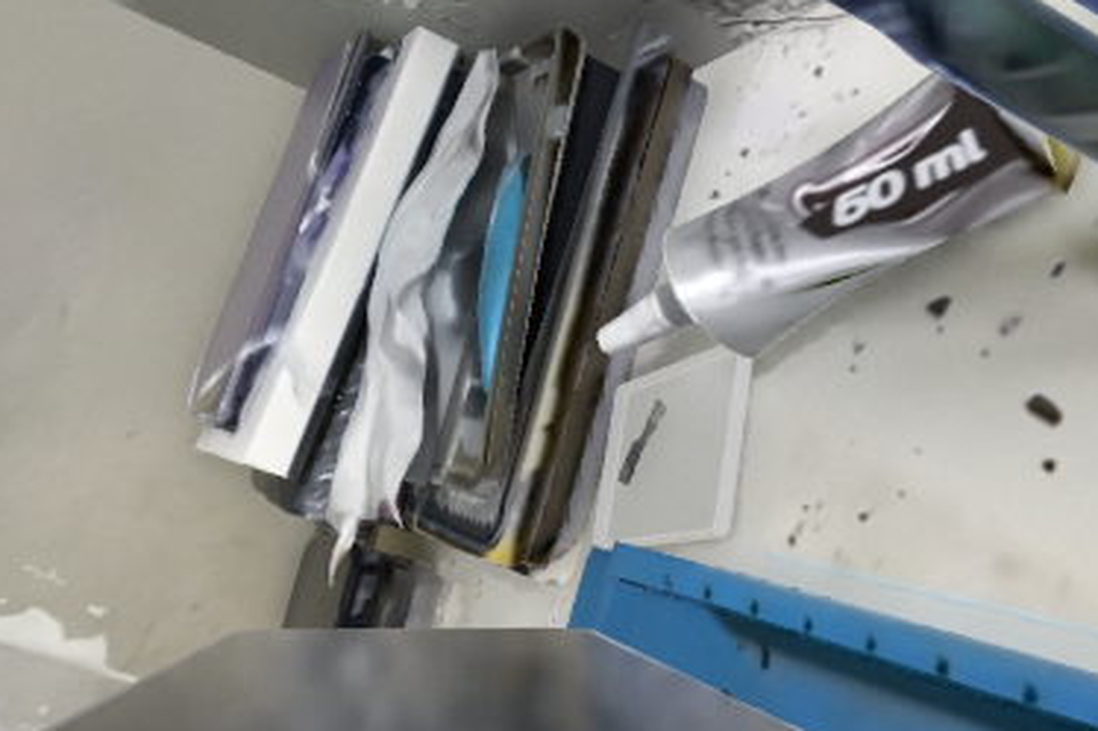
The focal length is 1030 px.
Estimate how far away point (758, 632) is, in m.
0.20
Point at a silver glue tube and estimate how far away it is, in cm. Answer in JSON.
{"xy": [782, 256], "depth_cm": 21.6}
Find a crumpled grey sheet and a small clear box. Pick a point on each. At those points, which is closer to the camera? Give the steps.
Crumpled grey sheet: pixel (388, 438), depth ≈ 29.1 cm
Small clear box: pixel (685, 427), depth ≈ 25.4 cm
Comparison: 25.4 < 29.1
Answer: small clear box
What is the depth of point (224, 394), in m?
0.33
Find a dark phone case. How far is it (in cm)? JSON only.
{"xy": [553, 92], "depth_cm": 28.2}
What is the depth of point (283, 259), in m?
0.34
